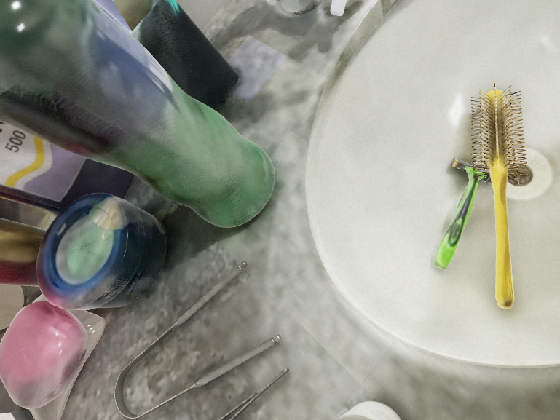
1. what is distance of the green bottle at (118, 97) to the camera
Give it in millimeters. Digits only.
154
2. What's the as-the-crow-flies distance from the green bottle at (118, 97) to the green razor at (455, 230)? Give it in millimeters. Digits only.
269
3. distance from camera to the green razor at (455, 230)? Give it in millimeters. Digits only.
311
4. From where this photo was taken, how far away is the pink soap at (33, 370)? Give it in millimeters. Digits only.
272
